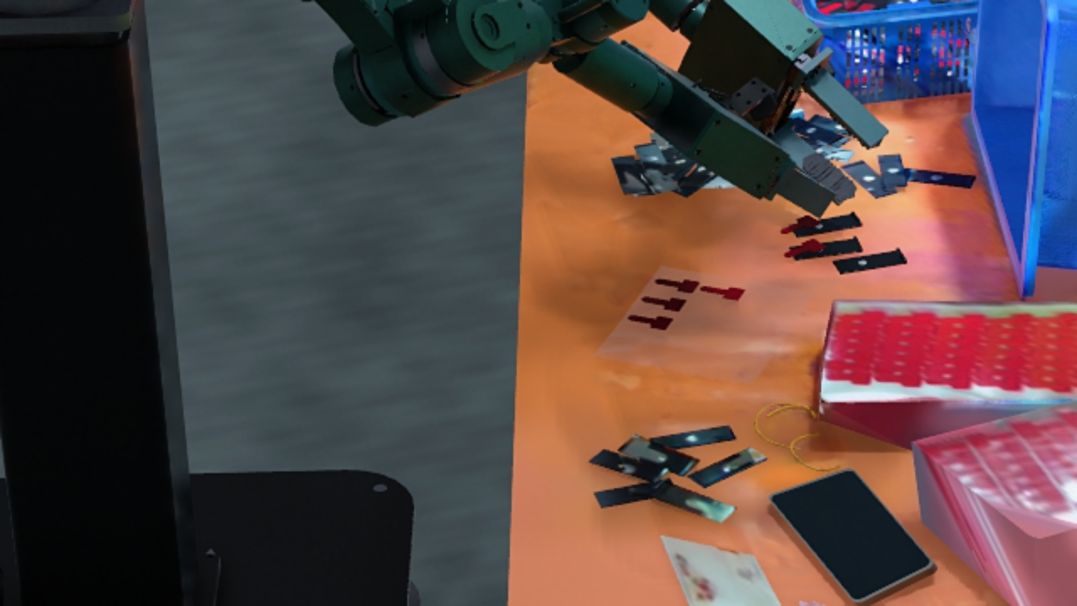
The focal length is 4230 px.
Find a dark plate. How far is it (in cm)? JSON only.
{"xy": [621, 169], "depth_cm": 362.6}
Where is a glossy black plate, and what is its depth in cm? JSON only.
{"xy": [647, 451], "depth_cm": 324.2}
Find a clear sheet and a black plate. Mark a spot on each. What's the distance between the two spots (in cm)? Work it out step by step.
Clear sheet: pixel (689, 335), depth ~ 338.6 cm
Black plate: pixel (833, 224), depth ~ 353.5 cm
Difference in the image plane ~ 15.6 cm
Depth difference = 353.5 - 338.6 = 14.9 cm
Straight-line distance = sqrt(difference in the image plane**2 + depth difference**2) = sqrt(15.6**2 + 14.9**2) = 21.6 cm
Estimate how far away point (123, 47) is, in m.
3.351
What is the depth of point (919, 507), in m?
3.146
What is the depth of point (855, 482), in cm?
318.7
